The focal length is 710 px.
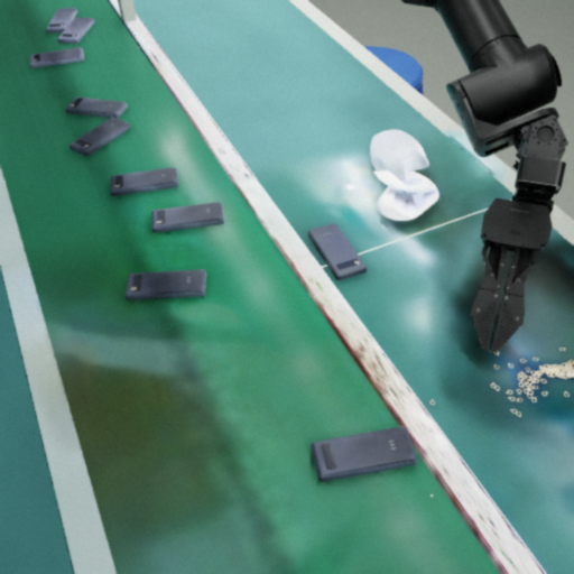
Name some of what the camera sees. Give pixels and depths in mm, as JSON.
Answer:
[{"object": "white bag", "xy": [394, 203], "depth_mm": 1061}, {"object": "blue-grey rectangular slab", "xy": [65, 20], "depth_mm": 1670}, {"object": "speckled edge strip", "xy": [350, 329], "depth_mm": 948}, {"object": "dark grey rectangular slab", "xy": [330, 240], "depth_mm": 1064}]

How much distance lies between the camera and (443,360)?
0.91 m

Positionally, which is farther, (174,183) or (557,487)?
(174,183)

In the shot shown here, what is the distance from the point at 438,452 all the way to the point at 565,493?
5.48 inches

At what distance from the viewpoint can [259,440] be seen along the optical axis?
0.83 m

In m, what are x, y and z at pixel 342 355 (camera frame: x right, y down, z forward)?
(0.072, 0.090, 0.920)

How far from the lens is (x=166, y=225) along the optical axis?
3.640ft

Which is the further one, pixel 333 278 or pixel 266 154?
pixel 266 154

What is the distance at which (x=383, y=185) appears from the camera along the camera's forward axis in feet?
3.85

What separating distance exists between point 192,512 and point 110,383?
0.22 metres

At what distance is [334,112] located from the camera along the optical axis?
1.34m

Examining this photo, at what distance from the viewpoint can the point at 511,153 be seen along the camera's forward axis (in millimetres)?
2503

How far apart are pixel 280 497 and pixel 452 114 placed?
2207 mm

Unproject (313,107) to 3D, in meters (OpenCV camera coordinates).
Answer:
(0.051, -0.346, 1.362)

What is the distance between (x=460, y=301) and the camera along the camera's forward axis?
0.98 metres

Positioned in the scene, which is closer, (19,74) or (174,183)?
(174,183)

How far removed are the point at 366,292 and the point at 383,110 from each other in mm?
490

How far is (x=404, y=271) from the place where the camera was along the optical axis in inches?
40.35
